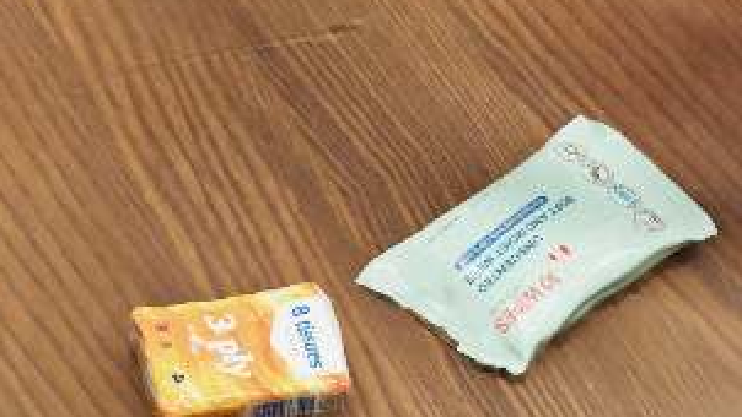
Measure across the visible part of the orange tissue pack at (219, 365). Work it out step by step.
Actual size ≈ 7.6 cm
Endpoints: (142, 378), (340, 345)
Apparent size = √((340 - 142)² + (378 - 345)²) = 201 px
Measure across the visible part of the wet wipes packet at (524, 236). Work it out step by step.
Actual size ≈ 6.7 cm
Endpoints: (488, 186), (582, 317)
Apparent size = √((582 - 488)² + (317 - 186)²) = 161 px
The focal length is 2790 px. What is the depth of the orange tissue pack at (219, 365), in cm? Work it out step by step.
Distance = focal length · actual size / apparent size = 2790 · 7.6 / 201 = 105.5 cm
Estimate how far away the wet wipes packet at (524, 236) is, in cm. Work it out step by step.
Distance = focal length · actual size / apparent size = 2790 · 6.7 / 161 = 116.1 cm
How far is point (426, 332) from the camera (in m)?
1.095
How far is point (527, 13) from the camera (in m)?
1.210
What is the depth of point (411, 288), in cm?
110.3
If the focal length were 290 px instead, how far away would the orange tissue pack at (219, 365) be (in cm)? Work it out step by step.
Distance = focal length · actual size / apparent size = 290 · 7.6 / 201 = 11.0 cm
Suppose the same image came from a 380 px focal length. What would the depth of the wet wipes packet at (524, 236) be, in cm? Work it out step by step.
Distance = focal length · actual size / apparent size = 380 · 6.7 / 161 = 15.8 cm
